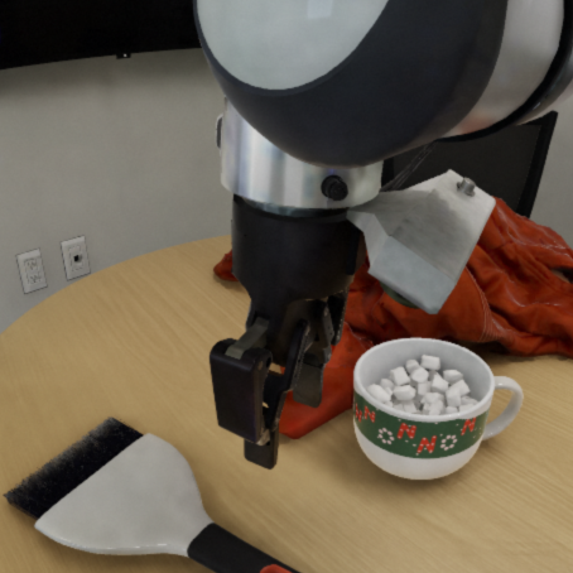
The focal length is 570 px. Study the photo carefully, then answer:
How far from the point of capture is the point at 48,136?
141.0 cm

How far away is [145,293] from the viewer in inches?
31.98

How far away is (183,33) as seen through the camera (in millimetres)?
1404

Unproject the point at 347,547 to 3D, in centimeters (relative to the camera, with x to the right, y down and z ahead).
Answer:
(4.1, 20.5, 41.2)

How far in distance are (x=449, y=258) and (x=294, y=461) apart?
0.32 metres

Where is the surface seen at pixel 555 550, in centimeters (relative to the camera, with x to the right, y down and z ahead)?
(20.4, 21.7, 38.1)

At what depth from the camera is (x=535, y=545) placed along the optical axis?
0.39 m

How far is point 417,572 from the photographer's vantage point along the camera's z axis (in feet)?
1.26

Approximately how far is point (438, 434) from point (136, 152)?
55.35 inches

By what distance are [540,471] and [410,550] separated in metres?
0.15

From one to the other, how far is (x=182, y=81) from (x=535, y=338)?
135.0 centimetres

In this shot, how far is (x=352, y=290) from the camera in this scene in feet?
2.29

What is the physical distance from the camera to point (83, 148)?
1.49 m

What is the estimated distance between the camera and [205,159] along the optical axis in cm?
177.1

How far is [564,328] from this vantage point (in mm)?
605

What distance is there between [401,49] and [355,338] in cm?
51.0

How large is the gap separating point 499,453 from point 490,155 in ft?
2.89

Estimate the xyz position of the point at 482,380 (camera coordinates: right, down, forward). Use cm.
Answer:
(17.1, 8.5, 47.4)
